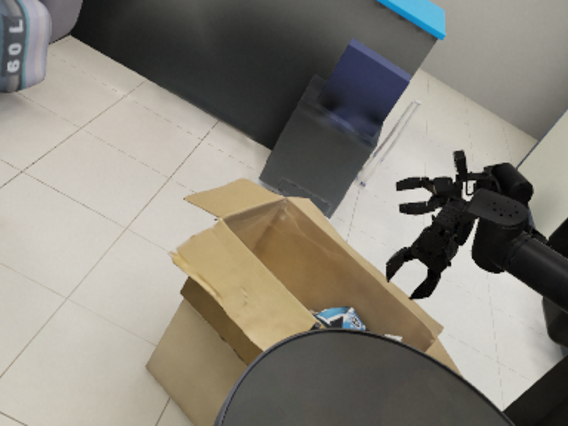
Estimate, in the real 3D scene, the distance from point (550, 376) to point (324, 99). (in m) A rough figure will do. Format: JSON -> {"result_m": 1.6}
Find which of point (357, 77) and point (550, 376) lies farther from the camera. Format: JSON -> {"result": "point (357, 77)"}
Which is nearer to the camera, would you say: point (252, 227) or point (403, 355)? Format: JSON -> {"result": "point (403, 355)"}
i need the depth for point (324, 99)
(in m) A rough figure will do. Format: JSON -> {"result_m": 2.8}
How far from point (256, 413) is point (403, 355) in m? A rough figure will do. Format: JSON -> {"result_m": 0.4}
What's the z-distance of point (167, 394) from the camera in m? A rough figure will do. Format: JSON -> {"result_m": 1.9}
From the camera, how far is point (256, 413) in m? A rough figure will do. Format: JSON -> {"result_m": 1.0}
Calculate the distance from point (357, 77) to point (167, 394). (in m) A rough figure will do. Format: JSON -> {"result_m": 1.6}
